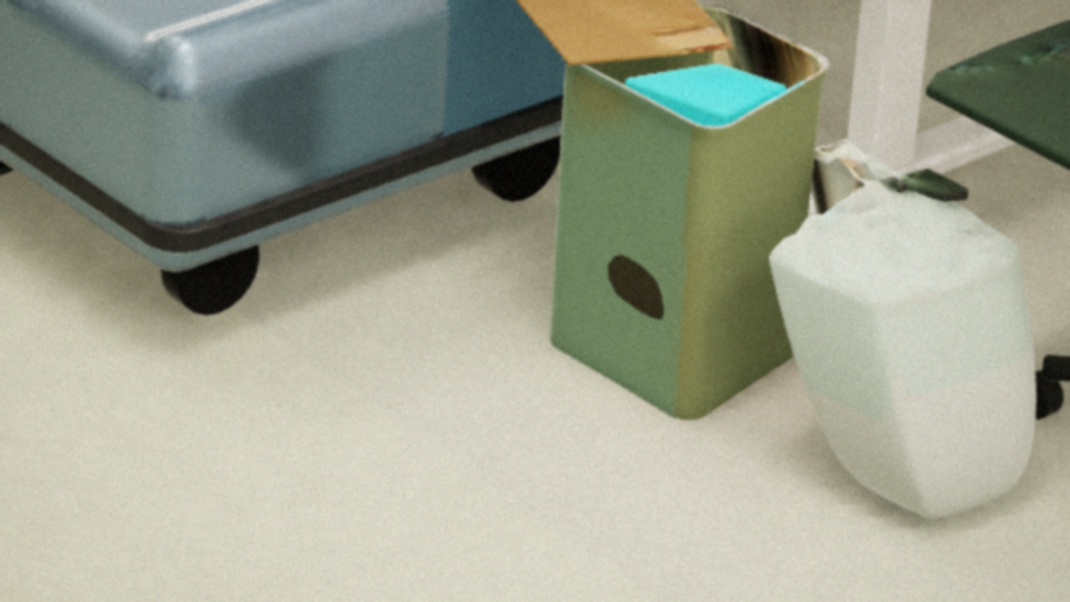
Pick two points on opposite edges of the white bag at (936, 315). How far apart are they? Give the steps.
Real size ≈ 26.8 cm
Opposite edges: (794, 355), (1024, 292)
Size in pixels = √((1024 − 794)² + (355 − 292)²) = 238 px
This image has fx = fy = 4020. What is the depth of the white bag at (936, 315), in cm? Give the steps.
Distance = focal length × real size / size in pixels = 4020 × 26.8 / 238 = 452.7 cm
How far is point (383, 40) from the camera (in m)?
4.702
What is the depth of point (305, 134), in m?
4.681
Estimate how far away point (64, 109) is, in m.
4.694
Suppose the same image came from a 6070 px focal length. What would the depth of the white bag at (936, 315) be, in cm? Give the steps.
Distance = focal length × real size / size in pixels = 6070 × 26.8 / 238 = 683.5 cm
